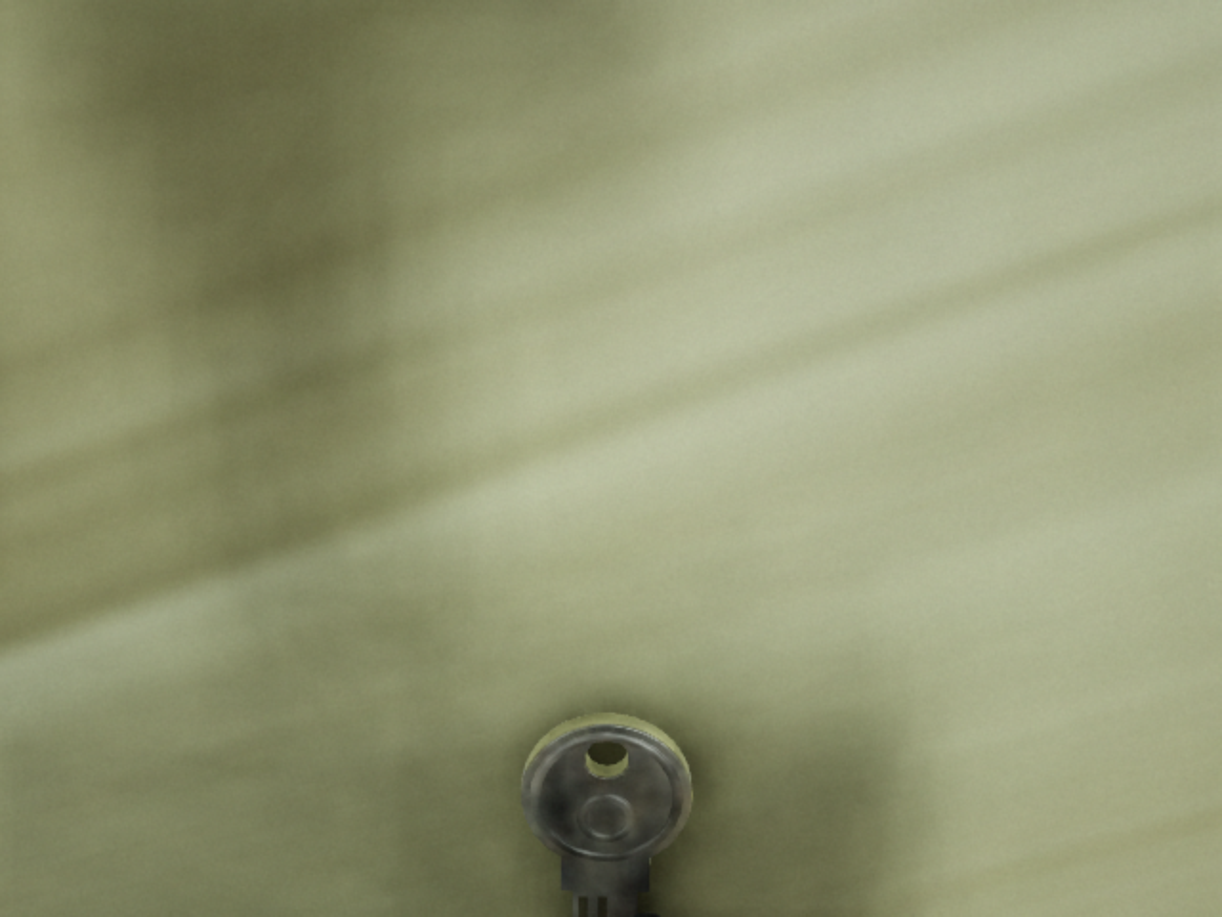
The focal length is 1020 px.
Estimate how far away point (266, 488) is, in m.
0.088
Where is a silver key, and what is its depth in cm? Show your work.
Position in the image: (627, 803)
Edge pixels: (523, 814), (689, 814)
Span in the image = 689 - 523 = 166 px
Real span: about 1.6 cm
Distance = focal length * real span / span in the image = 1020 * 1.6 / 166 = 9.8 cm
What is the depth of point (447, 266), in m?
0.083
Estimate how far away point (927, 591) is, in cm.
9.2
